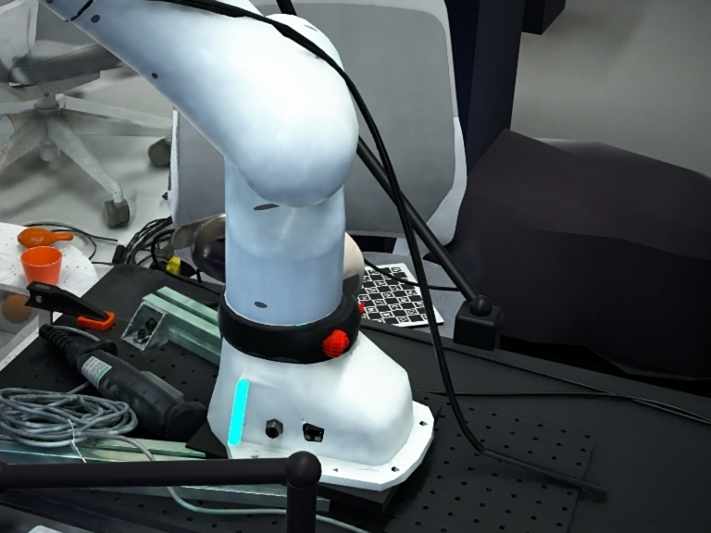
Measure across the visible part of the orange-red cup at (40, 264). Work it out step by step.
True size ≈ 5.3 cm
Endpoints: (22, 264), (60, 266)
Apparent size = √((60 − 22)² + (266 − 264)²) = 38 px
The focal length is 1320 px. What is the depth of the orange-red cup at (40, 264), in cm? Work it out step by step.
Distance = focal length × true size / apparent size = 1320 × 5.3 / 38 = 184.1 cm
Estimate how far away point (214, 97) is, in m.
1.065
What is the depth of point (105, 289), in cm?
162.1
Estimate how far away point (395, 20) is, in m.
2.114
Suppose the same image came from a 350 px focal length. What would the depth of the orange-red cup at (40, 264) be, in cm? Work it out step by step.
Distance = focal length × true size / apparent size = 350 × 5.3 / 38 = 48.8 cm
